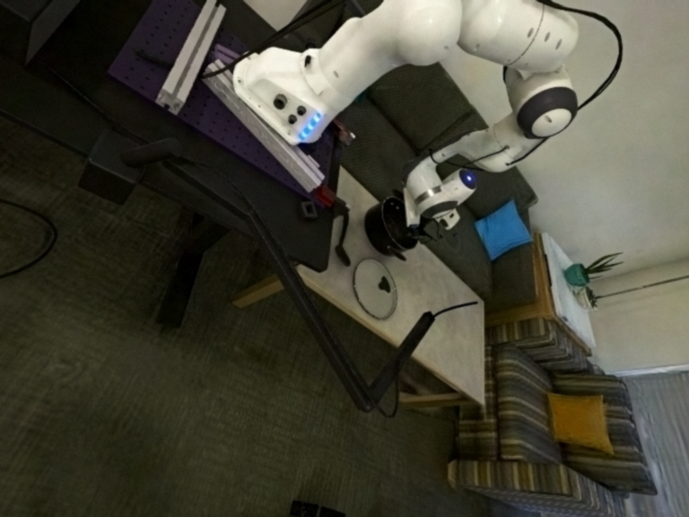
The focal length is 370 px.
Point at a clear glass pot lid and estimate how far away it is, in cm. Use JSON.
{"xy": [381, 295], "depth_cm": 134.6}
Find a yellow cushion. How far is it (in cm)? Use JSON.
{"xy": [581, 431], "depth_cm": 195.5}
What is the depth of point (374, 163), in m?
1.677
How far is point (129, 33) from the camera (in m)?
0.655
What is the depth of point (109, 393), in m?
1.093
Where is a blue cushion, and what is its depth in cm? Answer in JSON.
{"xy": [507, 221], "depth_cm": 218.7}
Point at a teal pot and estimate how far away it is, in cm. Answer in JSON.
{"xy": [575, 276], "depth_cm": 225.3}
